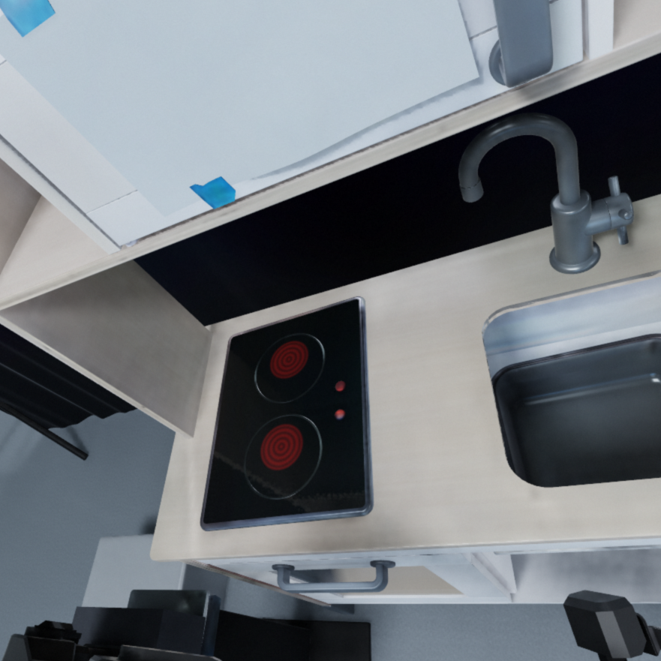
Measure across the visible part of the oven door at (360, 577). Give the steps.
True size: about 32.3 cm
Edge pixels: (249, 577), (494, 577)
Apparent size = 494 - 249 = 245 px
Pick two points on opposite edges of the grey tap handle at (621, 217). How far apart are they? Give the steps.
True size: about 6.8 cm
Edge pixels: (612, 176), (627, 243)
Apparent size = sqrt((627 - 612)^2 + (243 - 176)^2) = 69 px
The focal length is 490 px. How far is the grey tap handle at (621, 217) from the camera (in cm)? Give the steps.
Depth = focal length * true size / apparent size = 490 * 6.8 / 69 = 48.3 cm
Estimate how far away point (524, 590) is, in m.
0.751
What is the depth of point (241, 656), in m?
0.775
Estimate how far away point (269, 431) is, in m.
0.598
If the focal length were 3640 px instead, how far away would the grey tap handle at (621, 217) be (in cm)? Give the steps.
Depth = focal length * true size / apparent size = 3640 * 6.8 / 69 = 358.7 cm
